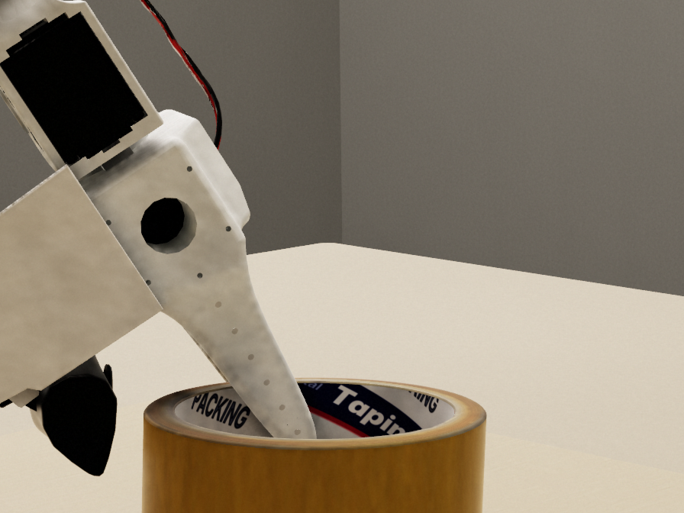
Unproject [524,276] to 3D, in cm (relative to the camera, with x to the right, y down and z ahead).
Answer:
(12.0, 1.3, 132.1)

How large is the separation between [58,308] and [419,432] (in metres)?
0.099

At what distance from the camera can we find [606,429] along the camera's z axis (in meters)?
0.925

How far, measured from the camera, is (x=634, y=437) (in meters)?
0.911

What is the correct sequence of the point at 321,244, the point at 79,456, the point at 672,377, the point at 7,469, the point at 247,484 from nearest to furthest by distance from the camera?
the point at 247,484, the point at 79,456, the point at 7,469, the point at 672,377, the point at 321,244

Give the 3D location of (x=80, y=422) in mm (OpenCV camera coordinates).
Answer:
(-68, 43, 527)

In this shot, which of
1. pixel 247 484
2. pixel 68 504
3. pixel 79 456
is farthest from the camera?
pixel 68 504

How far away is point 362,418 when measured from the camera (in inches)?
22.56

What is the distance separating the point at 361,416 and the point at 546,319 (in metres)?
0.617

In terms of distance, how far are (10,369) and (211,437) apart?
2.32 inches

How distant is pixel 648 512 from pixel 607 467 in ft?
0.209

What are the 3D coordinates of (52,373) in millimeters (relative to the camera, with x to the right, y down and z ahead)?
(-75, 30, 524)

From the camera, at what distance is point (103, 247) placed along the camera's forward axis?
0.522 metres

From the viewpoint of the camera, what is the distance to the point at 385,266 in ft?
4.477

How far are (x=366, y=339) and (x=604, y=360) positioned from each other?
0.460 feet

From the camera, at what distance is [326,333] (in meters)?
1.148

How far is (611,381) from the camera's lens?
1.021m

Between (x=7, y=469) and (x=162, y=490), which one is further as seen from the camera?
(x=7, y=469)

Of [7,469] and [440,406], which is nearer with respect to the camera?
[440,406]

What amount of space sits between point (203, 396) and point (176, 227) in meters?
0.048

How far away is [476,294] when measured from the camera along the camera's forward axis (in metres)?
1.261

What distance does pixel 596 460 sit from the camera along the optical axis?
32.57 inches
